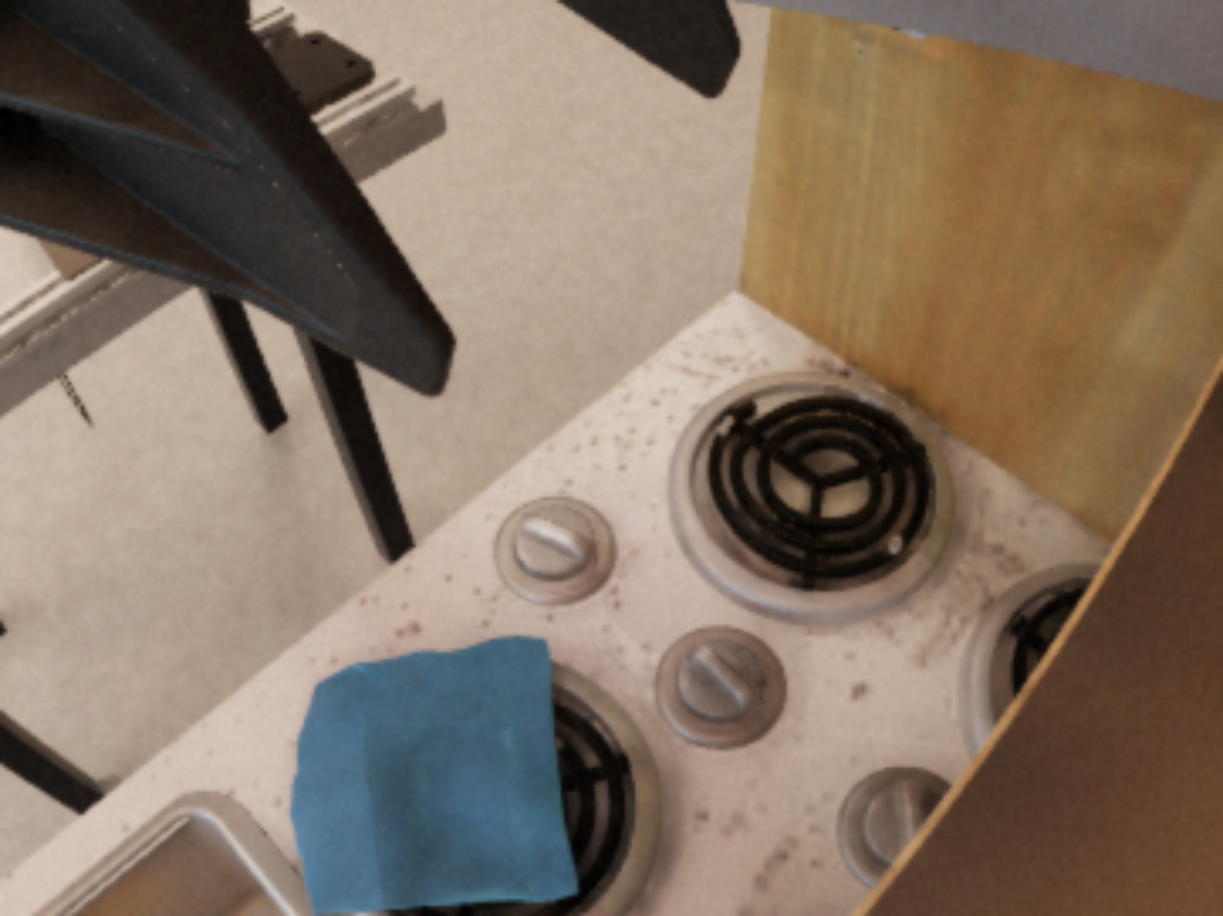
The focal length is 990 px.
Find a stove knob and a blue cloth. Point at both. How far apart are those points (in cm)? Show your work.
Stove knob: pixel (731, 687), depth ≈ 37.0 cm
Blue cloth: pixel (386, 768), depth ≈ 32.9 cm
Offset across the image ≈ 12.9 cm
Depth offset = 37.0 - 32.9 = 4.1 cm
Straight-line distance = sqrt(offset across the image^2 + depth offset^2) = sqrt(12.9^2 + 4.1^2) = 13.5 cm
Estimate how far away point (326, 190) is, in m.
0.098
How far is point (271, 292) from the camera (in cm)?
11.6
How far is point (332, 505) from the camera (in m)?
1.131
